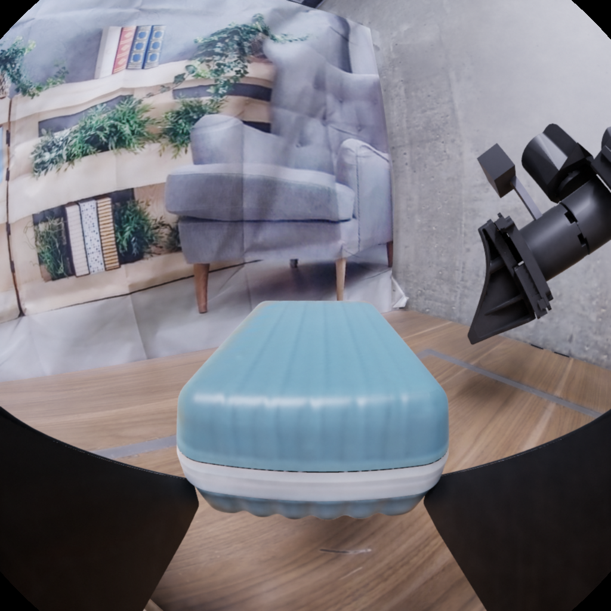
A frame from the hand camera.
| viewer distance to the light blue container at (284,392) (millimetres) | 63 |
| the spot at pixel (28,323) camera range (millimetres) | 344 |
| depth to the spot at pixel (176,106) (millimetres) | 369 |
